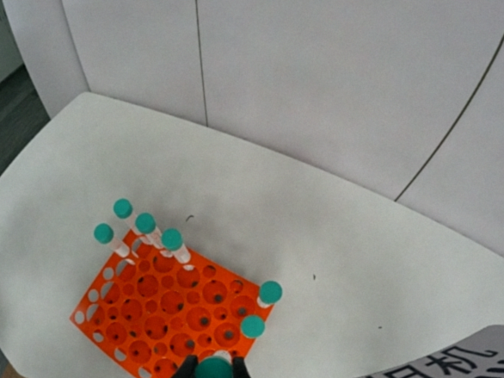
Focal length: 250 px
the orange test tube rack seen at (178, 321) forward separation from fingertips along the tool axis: 163 millimetres
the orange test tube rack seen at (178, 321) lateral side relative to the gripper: Left
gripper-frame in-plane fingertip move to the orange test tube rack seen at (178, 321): Left: 63 millimetres, down: 71 millimetres
